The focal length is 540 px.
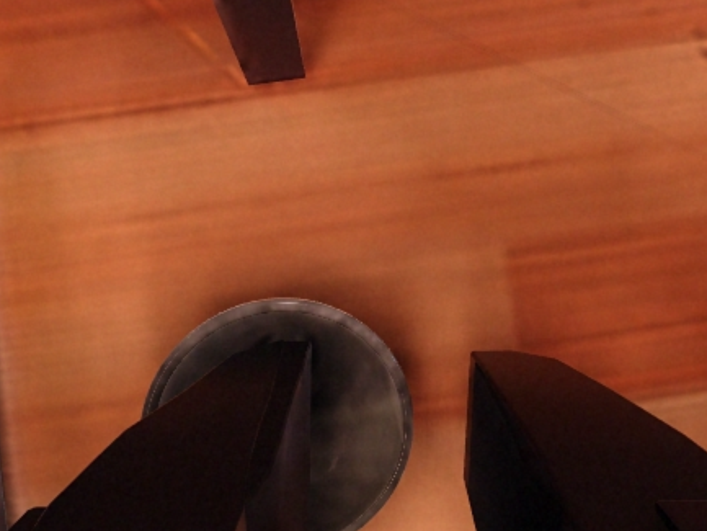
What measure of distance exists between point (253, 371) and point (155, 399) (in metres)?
0.015

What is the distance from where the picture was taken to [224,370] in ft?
0.215

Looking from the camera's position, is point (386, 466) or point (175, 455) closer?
point (175, 455)

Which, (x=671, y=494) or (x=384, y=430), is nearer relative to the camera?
(x=671, y=494)

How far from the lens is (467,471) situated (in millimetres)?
77

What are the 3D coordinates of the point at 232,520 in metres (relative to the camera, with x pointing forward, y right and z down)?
(0.039, -0.009, 0.018)

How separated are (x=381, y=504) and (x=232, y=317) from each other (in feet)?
0.111

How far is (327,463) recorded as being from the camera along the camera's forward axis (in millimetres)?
86

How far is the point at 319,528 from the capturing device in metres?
0.078

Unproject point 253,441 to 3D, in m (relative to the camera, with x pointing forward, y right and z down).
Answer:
(0.049, -0.009, 0.016)

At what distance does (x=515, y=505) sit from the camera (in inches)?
1.92

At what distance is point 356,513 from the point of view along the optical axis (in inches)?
3.03

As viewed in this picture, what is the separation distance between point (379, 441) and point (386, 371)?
12 millimetres

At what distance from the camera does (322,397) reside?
8.9 cm

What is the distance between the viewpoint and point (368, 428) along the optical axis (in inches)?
3.32

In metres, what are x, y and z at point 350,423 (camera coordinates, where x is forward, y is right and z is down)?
(0.087, 0.000, 0.026)

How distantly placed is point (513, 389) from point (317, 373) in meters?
0.037

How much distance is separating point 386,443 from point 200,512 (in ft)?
0.148

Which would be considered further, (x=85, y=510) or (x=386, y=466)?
(x=386, y=466)

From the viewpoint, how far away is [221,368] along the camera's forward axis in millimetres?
66
